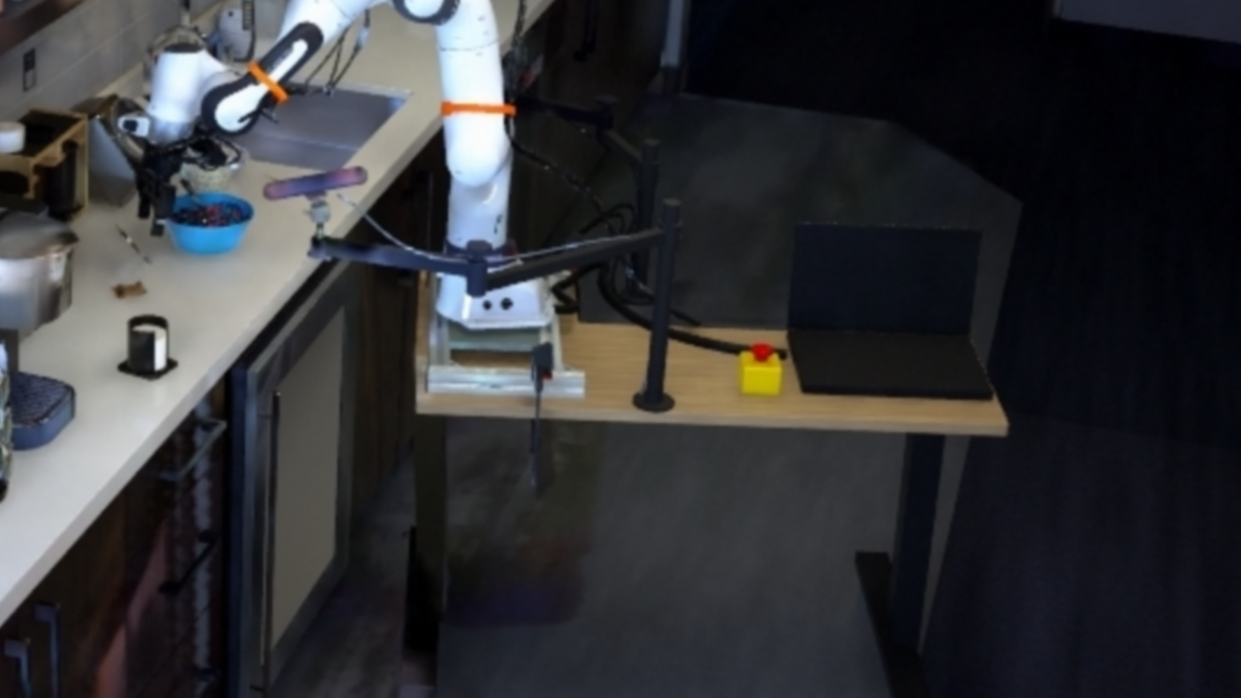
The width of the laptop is 0.35m.
